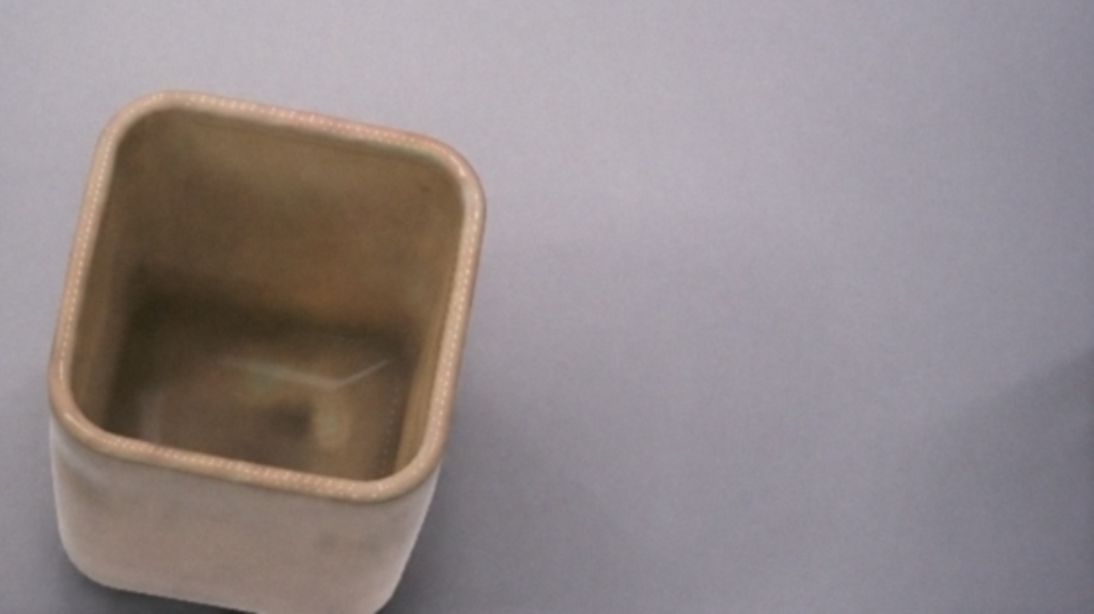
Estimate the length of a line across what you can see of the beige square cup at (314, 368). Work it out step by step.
Real size ≈ 8.0 cm
Edge pixels: (57, 321), (456, 394)
Apparent size = √((456 - 57)² + (394 - 321)²) = 406 px
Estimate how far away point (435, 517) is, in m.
0.69
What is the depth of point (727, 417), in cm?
70.4
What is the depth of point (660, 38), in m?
0.74
